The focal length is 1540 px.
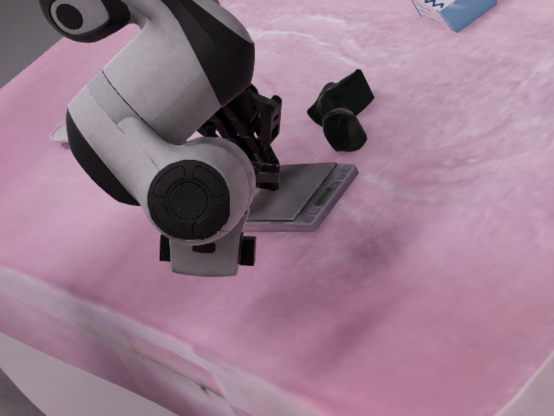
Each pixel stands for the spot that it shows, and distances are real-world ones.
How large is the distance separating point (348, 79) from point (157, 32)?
1.758 ft

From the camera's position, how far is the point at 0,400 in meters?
1.46

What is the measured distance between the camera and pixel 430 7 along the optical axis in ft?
6.18

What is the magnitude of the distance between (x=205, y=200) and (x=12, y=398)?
32.8cm

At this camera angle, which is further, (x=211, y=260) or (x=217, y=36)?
(x=211, y=260)

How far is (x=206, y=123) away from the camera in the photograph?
174.4cm

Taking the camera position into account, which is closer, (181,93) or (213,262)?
(181,93)

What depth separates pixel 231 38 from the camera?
131.2 cm

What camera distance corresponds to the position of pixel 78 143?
1.33m

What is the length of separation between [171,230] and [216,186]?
0.176 ft

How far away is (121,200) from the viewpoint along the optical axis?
1.35 metres

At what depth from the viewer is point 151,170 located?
1.29 m

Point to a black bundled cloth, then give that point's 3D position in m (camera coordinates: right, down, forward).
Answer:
(341,117), at (0.074, -0.103, 1.756)

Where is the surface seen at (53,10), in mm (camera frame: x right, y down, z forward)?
(-237, -210, 1639)

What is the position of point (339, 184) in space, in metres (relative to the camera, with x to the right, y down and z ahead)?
(0.068, -0.026, 1.695)

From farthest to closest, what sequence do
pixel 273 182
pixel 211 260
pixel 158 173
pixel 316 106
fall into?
pixel 316 106, pixel 273 182, pixel 211 260, pixel 158 173

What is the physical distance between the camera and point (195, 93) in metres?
1.31

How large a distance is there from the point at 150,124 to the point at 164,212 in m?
0.08
